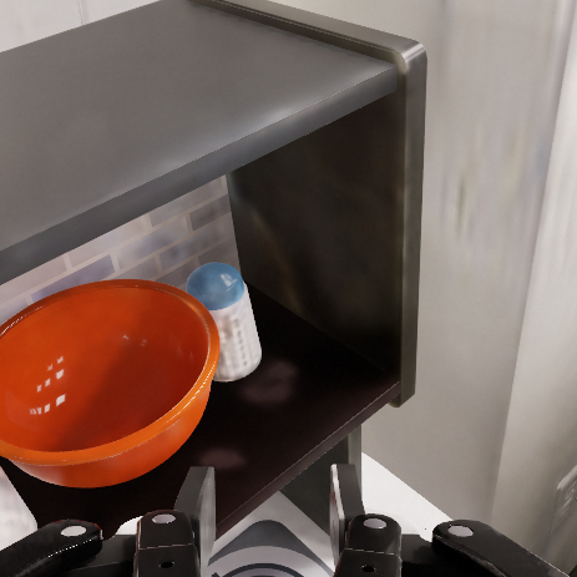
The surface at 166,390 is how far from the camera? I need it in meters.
Roughly 0.346 meters
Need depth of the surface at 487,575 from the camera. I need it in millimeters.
Roughly 138 millimeters
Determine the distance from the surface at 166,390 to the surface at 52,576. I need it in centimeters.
Roughly 19.9 centimeters
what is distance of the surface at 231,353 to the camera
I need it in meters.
Roughly 0.352 meters
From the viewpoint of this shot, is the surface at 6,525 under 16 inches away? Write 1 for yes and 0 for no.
1
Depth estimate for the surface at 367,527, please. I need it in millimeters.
Roughly 156 millimeters
